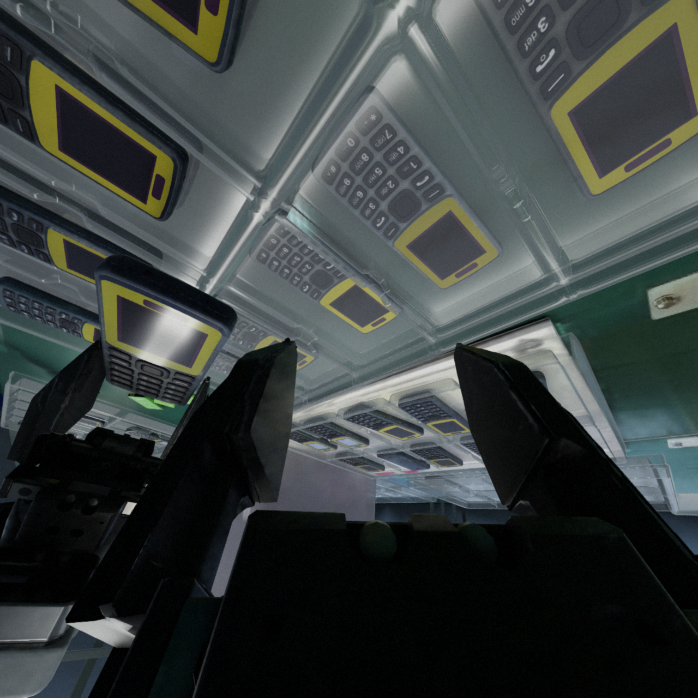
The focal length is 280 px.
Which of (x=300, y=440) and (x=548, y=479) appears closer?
(x=548, y=479)

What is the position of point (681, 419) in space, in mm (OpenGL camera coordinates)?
(422, -89, -350)

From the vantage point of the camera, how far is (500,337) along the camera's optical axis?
0.25 m

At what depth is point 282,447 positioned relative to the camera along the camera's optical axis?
0.08m

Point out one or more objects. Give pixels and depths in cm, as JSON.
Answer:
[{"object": "tray", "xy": [474, 492], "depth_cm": 75.2}]

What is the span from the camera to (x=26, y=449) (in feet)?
0.46

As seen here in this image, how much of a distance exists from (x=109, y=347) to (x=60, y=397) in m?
0.04

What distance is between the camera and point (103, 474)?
0.537 feet

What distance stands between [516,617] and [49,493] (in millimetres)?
205

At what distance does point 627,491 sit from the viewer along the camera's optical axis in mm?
44

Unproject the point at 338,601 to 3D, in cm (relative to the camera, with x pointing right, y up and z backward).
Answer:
(-0.1, -1.9, -2.0)

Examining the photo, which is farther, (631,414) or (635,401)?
(631,414)

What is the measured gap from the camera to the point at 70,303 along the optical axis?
0.837 ft

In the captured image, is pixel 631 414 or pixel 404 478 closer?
pixel 631 414

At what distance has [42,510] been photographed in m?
0.13

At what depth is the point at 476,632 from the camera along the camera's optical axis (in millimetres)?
19

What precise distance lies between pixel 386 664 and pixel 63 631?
0.17 m

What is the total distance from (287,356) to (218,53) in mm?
117
